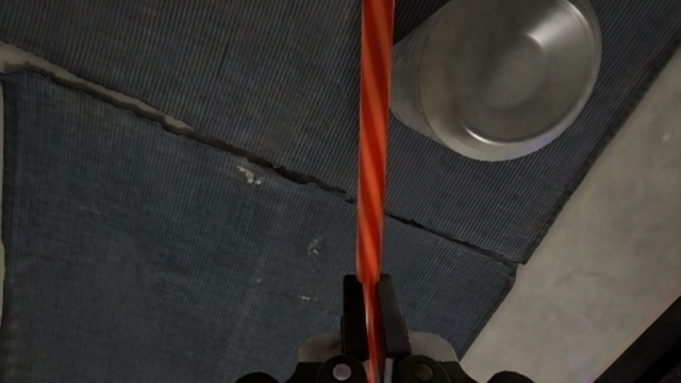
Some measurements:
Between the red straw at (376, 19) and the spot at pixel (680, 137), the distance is 301 mm.
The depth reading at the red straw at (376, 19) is 78 mm.
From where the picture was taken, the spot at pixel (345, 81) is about 217 mm away.
